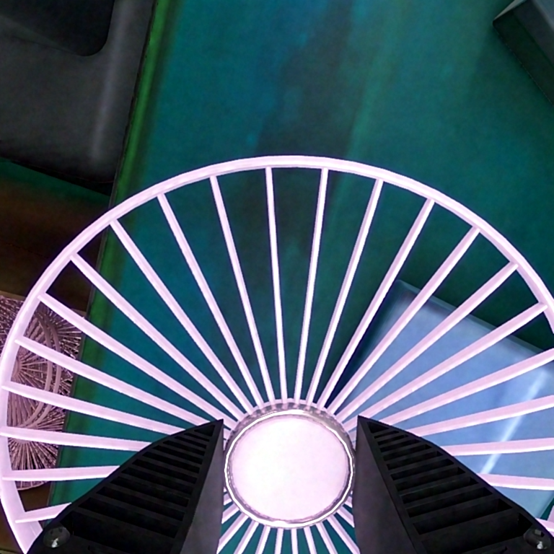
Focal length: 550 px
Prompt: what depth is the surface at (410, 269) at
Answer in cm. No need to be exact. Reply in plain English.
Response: Somewhere near 20 cm.

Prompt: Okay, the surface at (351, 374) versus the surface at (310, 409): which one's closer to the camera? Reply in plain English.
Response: the surface at (310, 409)

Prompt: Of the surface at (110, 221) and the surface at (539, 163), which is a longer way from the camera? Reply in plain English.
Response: I think the surface at (539, 163).

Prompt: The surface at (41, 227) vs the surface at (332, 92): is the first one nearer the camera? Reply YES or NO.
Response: NO

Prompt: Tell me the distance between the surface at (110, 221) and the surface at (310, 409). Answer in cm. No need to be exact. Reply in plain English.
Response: About 6 cm apart.

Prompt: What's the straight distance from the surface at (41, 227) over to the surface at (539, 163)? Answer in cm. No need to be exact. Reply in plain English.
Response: About 54 cm.

